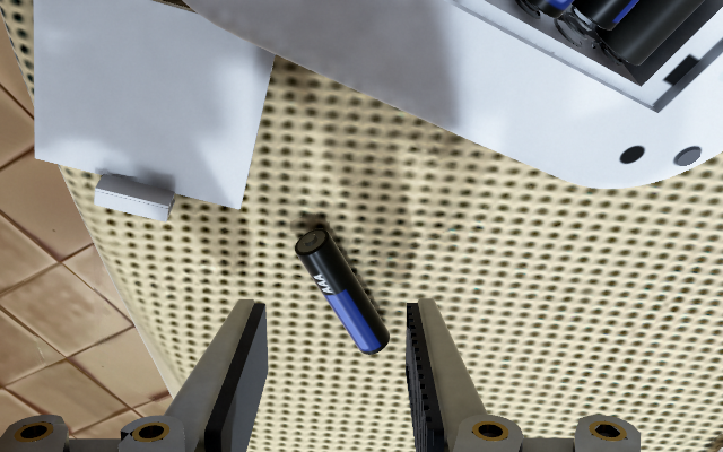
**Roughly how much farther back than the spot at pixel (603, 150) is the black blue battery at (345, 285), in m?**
0.065

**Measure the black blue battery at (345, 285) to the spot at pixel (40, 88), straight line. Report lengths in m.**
0.092

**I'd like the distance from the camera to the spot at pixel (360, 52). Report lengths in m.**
0.102

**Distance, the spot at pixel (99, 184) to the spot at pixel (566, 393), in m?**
0.160

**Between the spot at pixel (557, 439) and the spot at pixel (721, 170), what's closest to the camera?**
spot at pixel (557, 439)

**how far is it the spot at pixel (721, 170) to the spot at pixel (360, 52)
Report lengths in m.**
0.119

